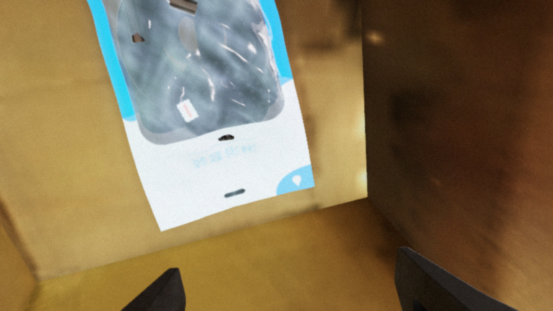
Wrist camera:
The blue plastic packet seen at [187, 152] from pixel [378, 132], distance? 8.1 in.
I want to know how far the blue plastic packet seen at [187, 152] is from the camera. 13.2 in.
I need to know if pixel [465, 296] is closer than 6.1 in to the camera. Yep.
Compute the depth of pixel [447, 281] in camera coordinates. 3.3 in.
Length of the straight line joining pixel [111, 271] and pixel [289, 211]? 8.4 in.
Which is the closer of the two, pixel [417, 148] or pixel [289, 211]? Pixel [417, 148].
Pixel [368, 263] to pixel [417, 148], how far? 5.0 in.
